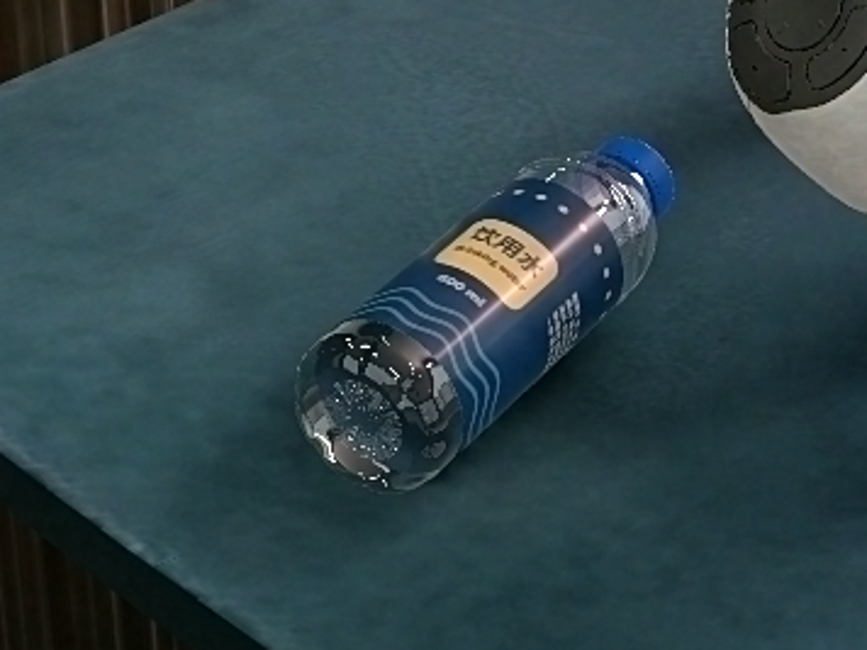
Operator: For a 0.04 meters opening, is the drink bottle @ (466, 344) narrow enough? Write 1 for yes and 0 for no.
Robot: 0
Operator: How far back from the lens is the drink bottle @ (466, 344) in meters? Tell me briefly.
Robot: I'd say 1.38 meters.
